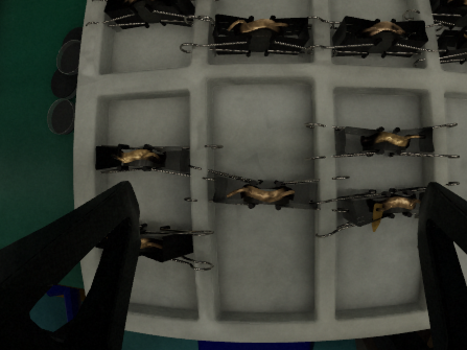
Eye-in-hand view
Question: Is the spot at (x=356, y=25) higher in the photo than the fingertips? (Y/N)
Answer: Y.

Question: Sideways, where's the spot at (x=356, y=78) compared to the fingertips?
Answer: 6.6 centimetres right.

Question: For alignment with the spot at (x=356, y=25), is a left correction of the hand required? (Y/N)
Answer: N.

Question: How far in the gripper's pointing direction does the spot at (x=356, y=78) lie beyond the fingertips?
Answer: Approx. 17.9 centimetres.

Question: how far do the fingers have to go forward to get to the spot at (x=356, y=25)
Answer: Approx. 20.6 centimetres.

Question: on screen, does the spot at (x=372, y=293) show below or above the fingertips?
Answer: Below.

